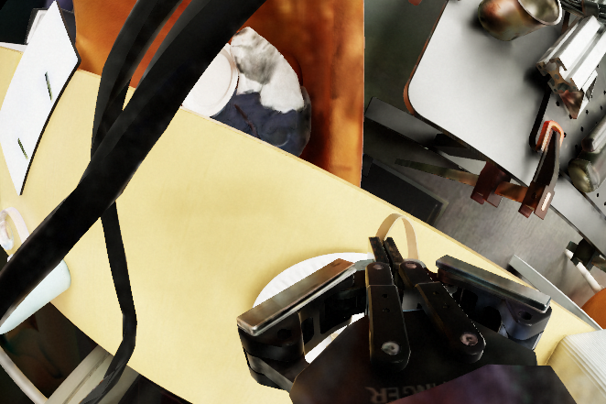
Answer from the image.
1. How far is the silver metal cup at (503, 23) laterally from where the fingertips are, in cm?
Estimate: 12.7 cm right.
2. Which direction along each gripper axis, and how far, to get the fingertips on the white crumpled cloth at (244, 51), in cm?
Move 18.6 cm left, 22.4 cm up and 32.4 cm forward.
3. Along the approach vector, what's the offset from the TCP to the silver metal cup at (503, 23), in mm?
68 mm from the fingertips.
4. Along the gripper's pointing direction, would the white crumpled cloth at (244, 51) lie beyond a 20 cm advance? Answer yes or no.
Yes.
